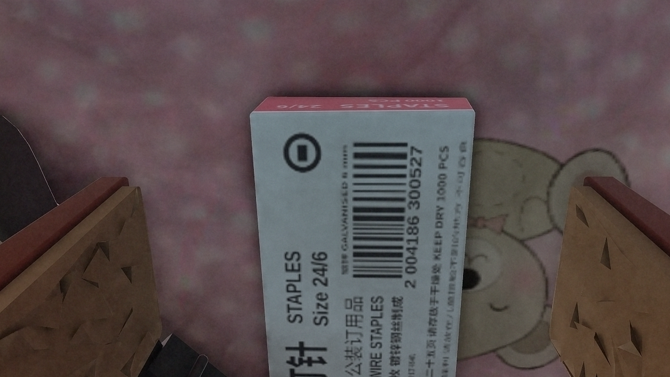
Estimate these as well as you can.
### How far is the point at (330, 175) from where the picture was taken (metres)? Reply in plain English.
0.093 meters.

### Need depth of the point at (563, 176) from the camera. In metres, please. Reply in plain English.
About 0.109 meters.

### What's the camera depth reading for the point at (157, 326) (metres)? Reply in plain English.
Around 0.074 meters.

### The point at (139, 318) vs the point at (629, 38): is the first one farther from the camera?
no

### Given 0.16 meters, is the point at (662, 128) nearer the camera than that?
yes

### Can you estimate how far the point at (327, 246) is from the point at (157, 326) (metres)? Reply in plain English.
I'd say 0.034 meters.

